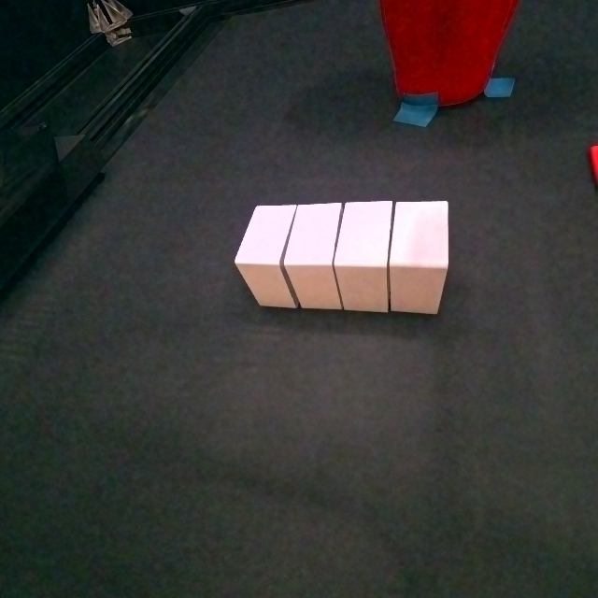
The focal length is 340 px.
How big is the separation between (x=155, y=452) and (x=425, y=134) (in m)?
0.249

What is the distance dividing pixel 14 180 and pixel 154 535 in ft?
0.830

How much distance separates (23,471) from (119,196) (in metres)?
0.201

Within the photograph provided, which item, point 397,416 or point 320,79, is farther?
point 320,79

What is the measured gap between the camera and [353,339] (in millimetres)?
161

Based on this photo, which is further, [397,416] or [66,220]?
[66,220]

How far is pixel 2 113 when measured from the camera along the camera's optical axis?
403mm

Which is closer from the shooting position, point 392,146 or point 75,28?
point 392,146

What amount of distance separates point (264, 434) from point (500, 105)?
258mm

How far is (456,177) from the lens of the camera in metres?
0.204

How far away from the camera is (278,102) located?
0.305 m

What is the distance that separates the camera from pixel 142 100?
37.5cm

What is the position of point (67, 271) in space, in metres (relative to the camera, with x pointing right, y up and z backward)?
(-0.160, 0.019, -0.237)

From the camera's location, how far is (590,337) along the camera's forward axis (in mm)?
138

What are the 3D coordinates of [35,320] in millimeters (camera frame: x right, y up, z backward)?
(-166, -14, -217)

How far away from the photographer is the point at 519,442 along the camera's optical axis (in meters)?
0.124

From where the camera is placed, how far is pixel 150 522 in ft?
0.447
